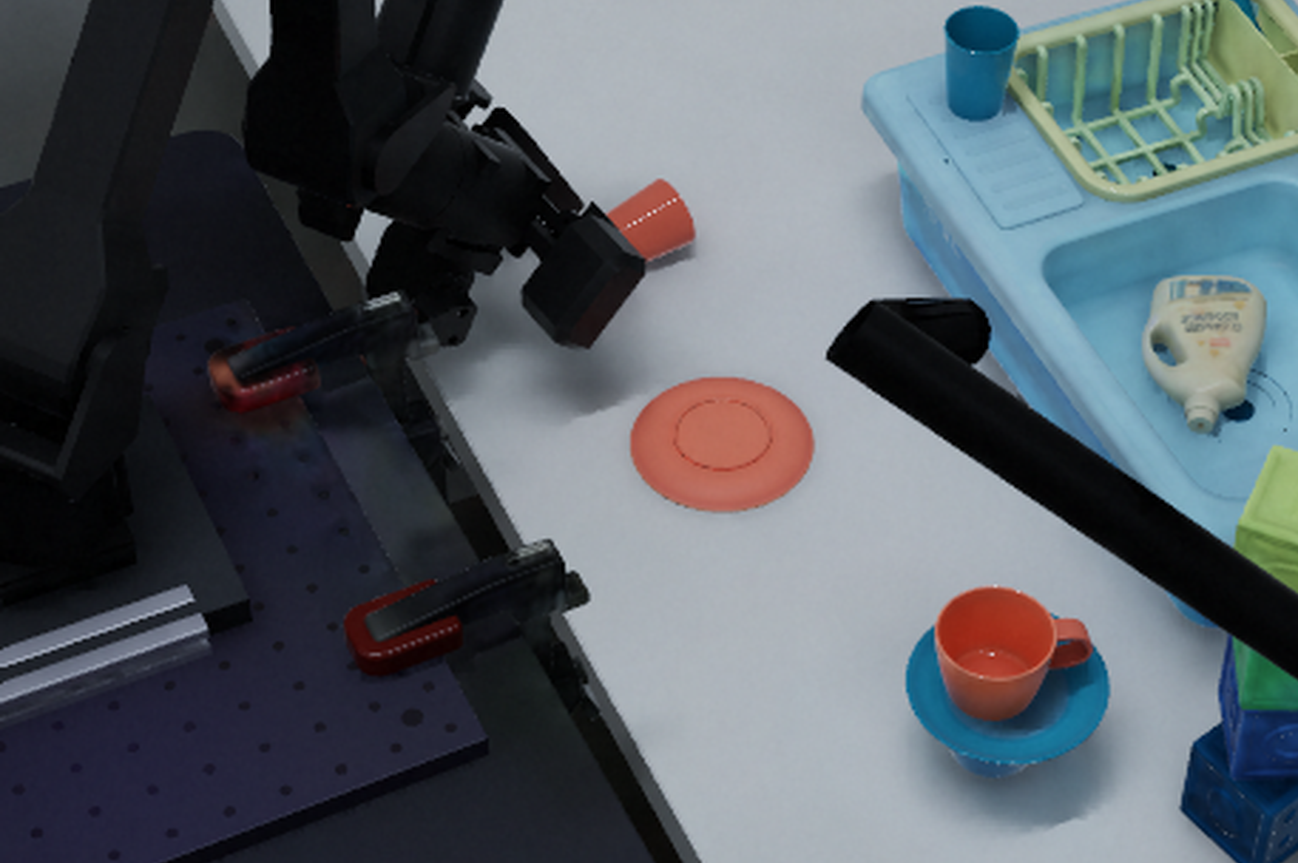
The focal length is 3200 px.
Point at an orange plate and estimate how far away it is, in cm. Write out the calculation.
Pixel: (671, 438)
Opposite edges: (630, 445), (815, 445)
Span in pixels = 815 − 630 = 185 px
Real span ≈ 9.8 cm
Distance from the camera = focal length × real span / span in pixels = 3200 × 9.8 / 185 = 169.5 cm
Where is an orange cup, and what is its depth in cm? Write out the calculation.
Pixel: (989, 662)
Opposite edges: (946, 687), (1045, 608)
Span in pixels = √((1045 − 946)² + (687 − 608)²) = 127 px
Real span ≈ 6.1 cm
Distance from the camera = focal length × real span / span in pixels = 3200 × 6.1 / 127 = 153.7 cm
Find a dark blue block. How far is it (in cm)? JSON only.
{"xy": [1256, 813], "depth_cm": 149.7}
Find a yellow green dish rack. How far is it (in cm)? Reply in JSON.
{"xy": [1288, 75], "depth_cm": 179.6}
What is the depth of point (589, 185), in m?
1.848
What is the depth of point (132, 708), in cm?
140.7
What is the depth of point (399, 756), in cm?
139.6
